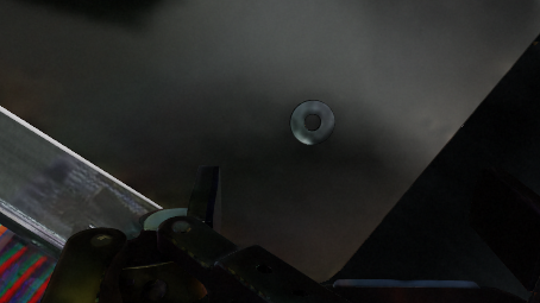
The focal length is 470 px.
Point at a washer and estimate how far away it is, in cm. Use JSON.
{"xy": [326, 131], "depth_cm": 19.8}
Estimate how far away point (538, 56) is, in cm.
100.9
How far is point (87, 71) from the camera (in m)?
0.20
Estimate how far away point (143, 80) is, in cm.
19.6
